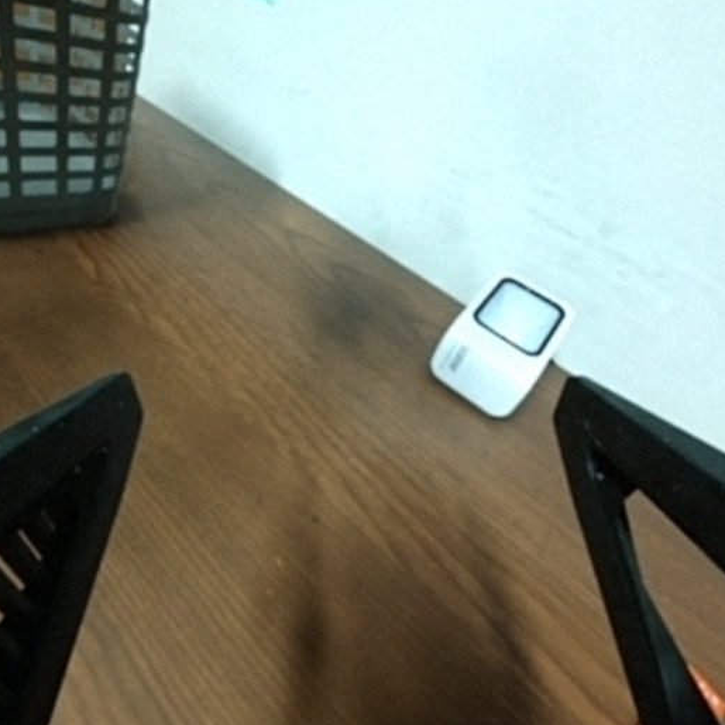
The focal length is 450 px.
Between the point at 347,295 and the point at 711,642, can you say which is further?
the point at 347,295

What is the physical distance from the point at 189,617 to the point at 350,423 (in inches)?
6.92

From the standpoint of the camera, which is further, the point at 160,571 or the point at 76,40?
the point at 76,40

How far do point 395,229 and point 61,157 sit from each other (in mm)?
395

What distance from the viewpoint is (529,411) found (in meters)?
0.48

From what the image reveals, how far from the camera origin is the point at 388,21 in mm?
506

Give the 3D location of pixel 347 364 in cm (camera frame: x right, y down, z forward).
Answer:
(-1.6, -0.3, 43.4)

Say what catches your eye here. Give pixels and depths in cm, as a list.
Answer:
- white barcode scanner (519, 327): 44.6 cm

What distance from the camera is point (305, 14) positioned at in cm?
55.6

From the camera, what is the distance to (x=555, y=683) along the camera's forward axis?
11.58 inches

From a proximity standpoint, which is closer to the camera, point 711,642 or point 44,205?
point 711,642

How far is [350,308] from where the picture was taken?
50.5 centimetres

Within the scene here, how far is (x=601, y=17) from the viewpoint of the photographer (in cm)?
40.8

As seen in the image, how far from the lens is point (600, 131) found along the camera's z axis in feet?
1.47

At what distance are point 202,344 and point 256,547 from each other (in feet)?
0.59

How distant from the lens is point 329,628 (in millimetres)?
269

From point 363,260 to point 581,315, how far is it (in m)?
0.28

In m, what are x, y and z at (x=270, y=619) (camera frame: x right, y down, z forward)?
(-0.051, 0.135, 0.261)
